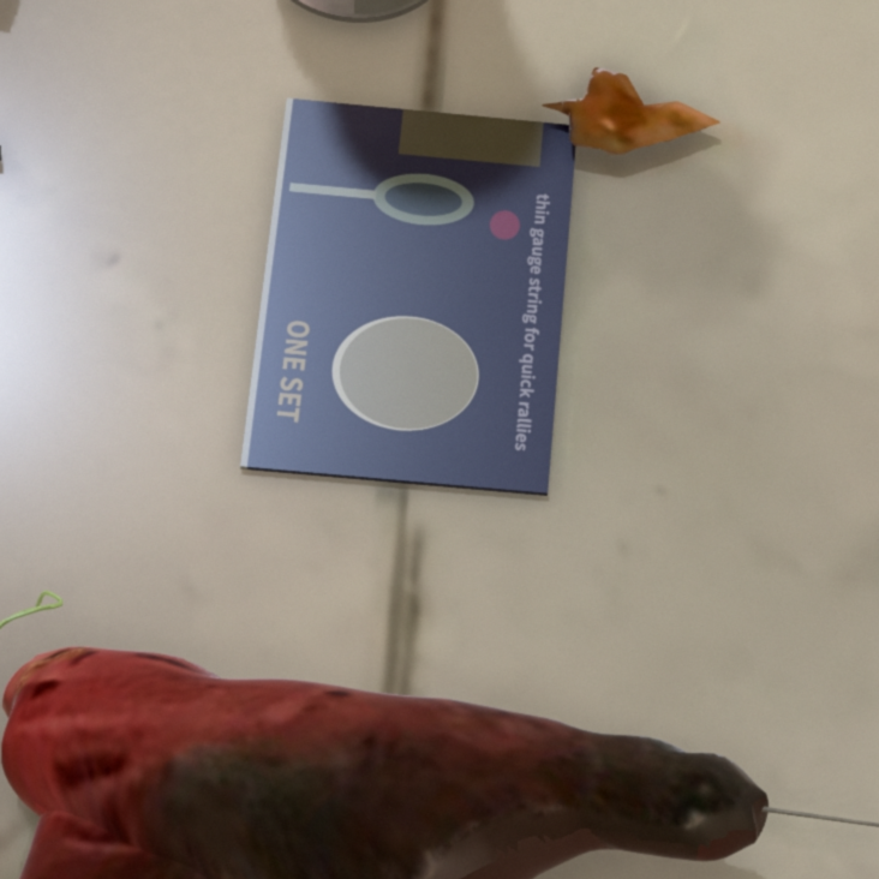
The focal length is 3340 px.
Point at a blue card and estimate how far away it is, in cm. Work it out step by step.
Pixel: (441, 315)
Endpoints: (263, 283), (563, 310)
Size in pixels = sqrt((563 - 263)**2 + (310 - 283)**2) = 301 px
True size ~ 9.4 cm
Depth = focal length * true size / size in pixels = 3340 * 9.4 / 301 = 104.3 cm
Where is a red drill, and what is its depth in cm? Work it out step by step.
Pixel: (250, 773)
Endpoints: (8, 784), (755, 784)
Size in pixels = 755 - 8 = 747 px
True size ~ 20.8 cm
Depth = focal length * true size / size in pixels = 3340 * 20.8 / 747 = 93.0 cm
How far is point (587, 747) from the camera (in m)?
0.936
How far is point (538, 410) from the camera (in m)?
1.028
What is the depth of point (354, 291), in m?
1.040
